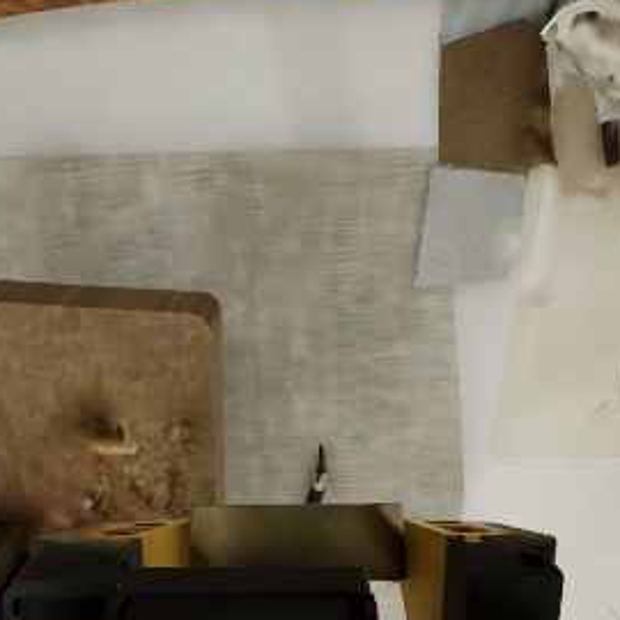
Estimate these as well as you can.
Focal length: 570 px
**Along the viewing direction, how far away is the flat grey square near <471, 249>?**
50.0 centimetres

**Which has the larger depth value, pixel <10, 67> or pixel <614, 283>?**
pixel <614, 283>

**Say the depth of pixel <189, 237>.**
49.1 centimetres

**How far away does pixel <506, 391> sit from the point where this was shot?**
56.5 centimetres

